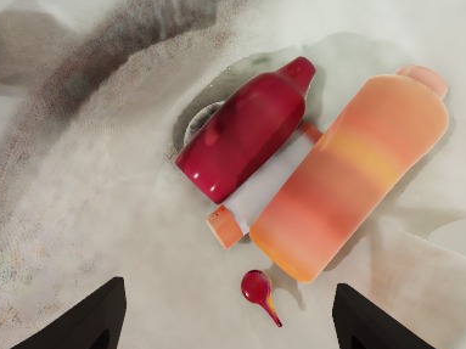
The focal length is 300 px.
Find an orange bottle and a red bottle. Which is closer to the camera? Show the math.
Orange bottle: at (372, 142), depth ~ 23.9 cm
Red bottle: at (241, 114), depth ~ 30.0 cm
Comparison: 23.9 < 30.0
Closer: orange bottle
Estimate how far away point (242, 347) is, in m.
0.281
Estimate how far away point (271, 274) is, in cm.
31.1
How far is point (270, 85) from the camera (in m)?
0.303
